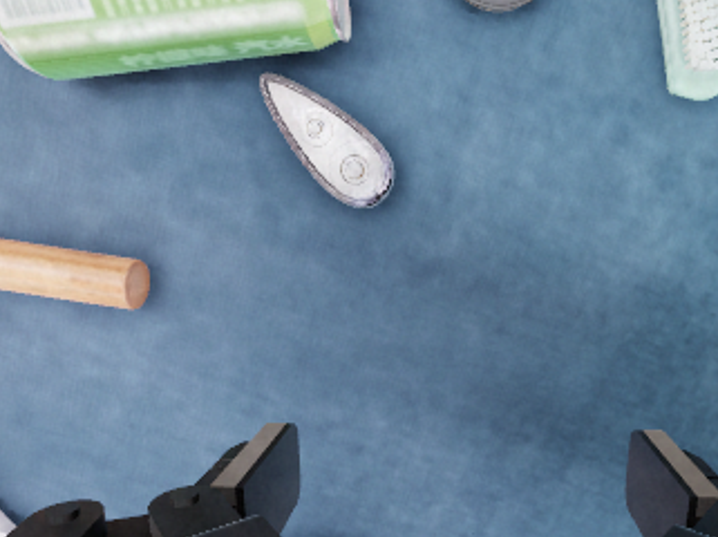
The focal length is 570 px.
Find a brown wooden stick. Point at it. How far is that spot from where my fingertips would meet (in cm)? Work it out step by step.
Where the fingertips would meet: pixel (462, 451), depth ≈ 15.2 cm
Brown wooden stick: pixel (63, 265), depth ≈ 28.6 cm
Forward = object depth − fingertip depth = 28.6 − 15.2 = 13.4 cm
Right of the fingertips ≈ -19.7 cm
Down from the fingertips ≈ -7.0 cm
Distance = √(forward² + right² + down²) = √(13.4² + (-19.7)² + (-7.0)²) = 24.8 cm
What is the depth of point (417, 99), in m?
0.286
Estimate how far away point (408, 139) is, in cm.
29.1
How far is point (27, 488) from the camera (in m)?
0.344
